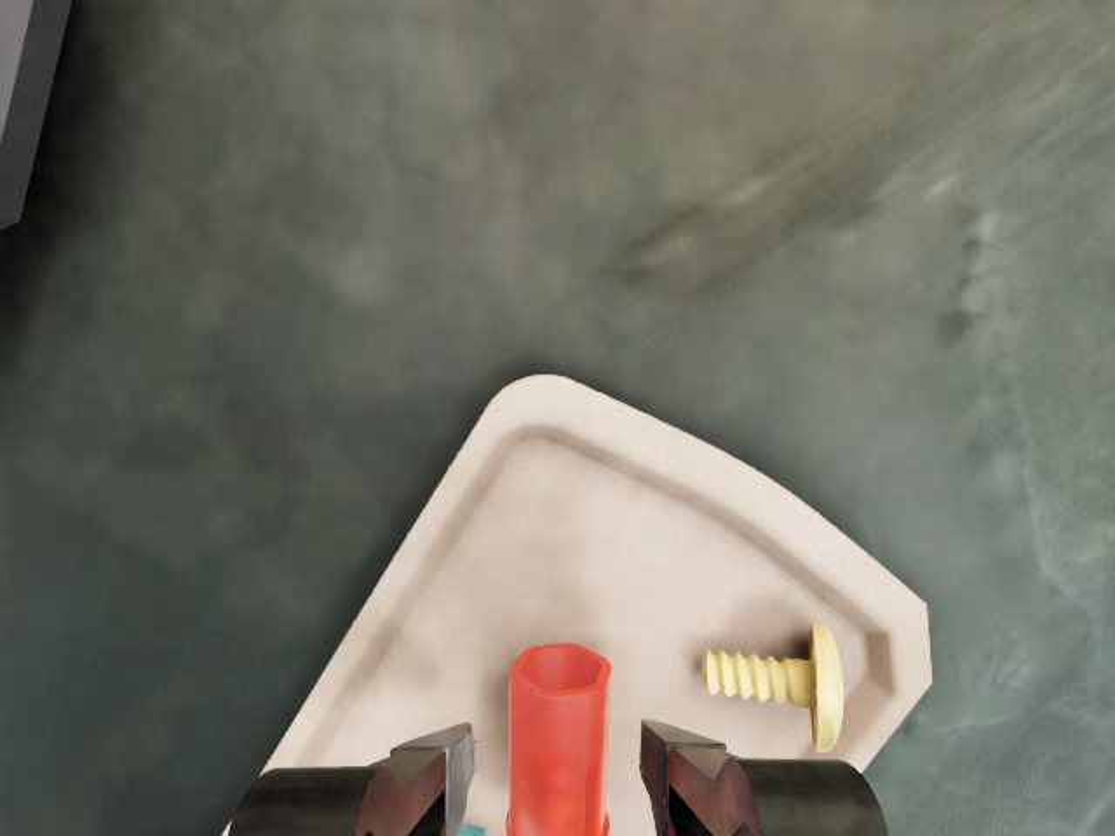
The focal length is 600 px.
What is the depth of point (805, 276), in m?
0.17
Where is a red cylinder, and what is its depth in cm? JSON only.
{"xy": [568, 732], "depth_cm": 15.6}
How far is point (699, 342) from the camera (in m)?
0.17
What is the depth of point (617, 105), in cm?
16.3
